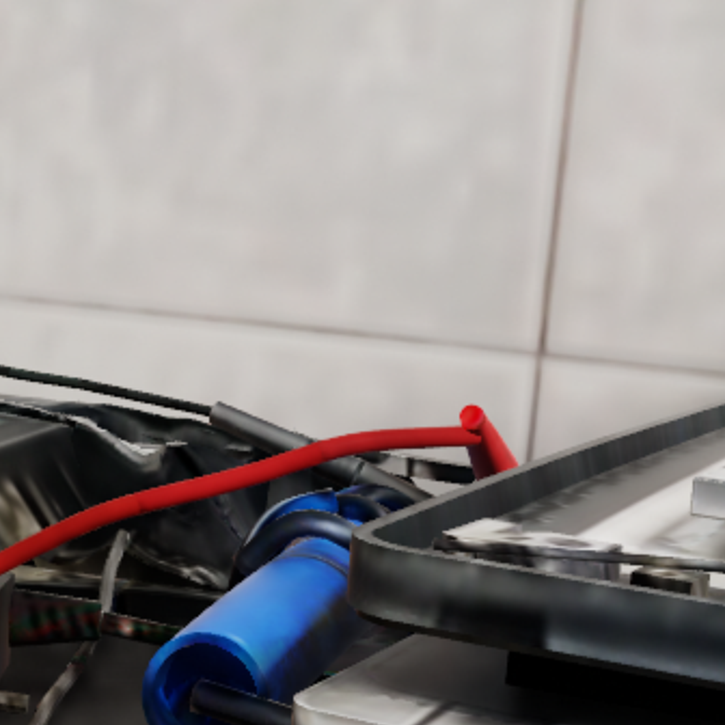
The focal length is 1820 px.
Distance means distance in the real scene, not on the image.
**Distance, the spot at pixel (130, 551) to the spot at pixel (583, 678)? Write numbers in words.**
twenty centimetres

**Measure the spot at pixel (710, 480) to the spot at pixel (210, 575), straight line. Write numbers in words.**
nineteen centimetres

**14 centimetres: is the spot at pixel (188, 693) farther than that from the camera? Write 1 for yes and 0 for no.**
1

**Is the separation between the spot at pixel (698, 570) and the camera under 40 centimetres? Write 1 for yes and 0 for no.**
1

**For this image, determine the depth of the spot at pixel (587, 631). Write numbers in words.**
seventeen centimetres

